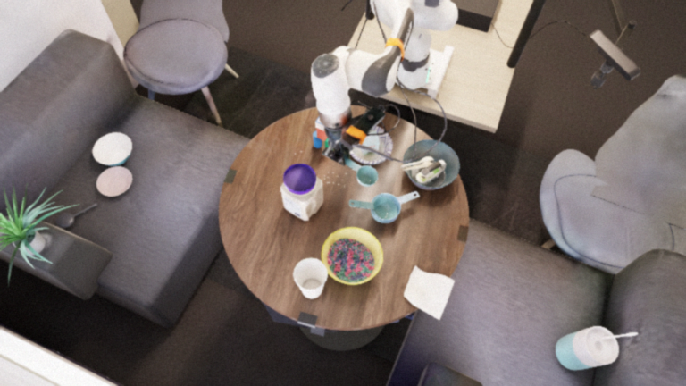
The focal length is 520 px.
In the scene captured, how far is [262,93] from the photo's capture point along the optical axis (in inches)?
125.51

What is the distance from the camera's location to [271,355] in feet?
8.009

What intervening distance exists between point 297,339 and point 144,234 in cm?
85.7

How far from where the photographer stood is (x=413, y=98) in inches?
84.24

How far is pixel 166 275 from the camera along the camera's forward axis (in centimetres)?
218.8

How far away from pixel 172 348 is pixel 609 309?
1.930m

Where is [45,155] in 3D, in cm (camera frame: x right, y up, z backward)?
(-128.5, 16.4, -224.9)

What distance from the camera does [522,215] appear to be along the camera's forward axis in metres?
2.819

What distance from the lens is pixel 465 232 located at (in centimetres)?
158.0

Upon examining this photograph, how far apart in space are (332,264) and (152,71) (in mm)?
1712

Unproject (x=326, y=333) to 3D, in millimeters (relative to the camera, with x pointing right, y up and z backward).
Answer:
(-79, -669, -2482)

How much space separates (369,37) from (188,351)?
1659mm

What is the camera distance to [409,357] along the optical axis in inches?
80.23

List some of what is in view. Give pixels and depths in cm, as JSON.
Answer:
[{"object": "teal measuring cup", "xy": [363, 173], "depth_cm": 153.5}, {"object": "chair", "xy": [171, 61], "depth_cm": 270.1}, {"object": "green plant", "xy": [27, 244], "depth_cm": 180.2}, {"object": "yellow bowl", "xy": [378, 255], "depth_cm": 149.3}, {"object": "ladle", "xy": [68, 221], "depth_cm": 226.2}]

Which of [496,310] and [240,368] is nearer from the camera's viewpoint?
[496,310]

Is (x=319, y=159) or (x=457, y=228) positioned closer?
(x=457, y=228)

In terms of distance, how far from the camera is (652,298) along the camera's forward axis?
1.866 metres

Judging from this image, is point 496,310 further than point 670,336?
Yes
